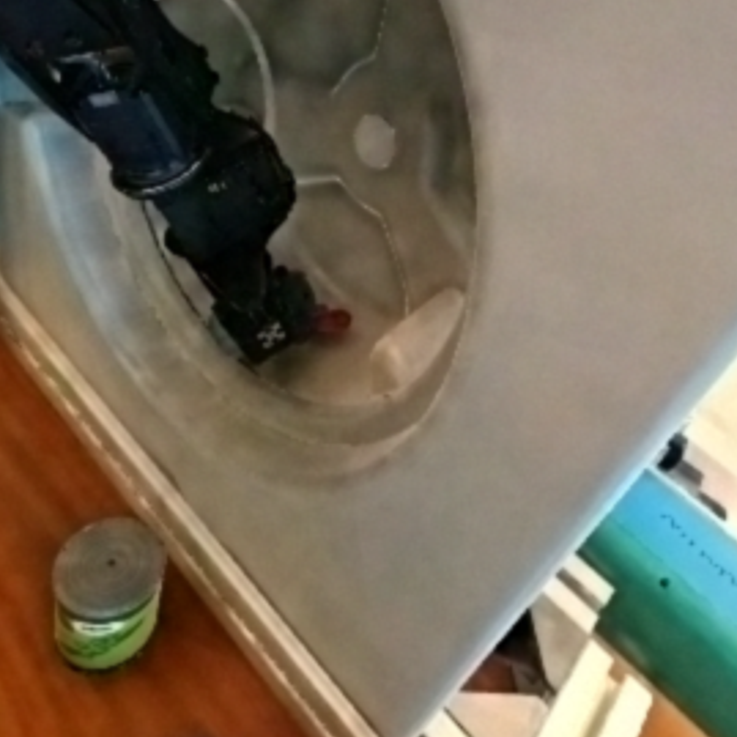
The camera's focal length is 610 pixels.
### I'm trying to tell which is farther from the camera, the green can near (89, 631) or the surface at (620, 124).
The green can near (89, 631)

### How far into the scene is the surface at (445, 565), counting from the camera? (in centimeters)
20.8 cm

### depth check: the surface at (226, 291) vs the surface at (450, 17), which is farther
The surface at (226, 291)

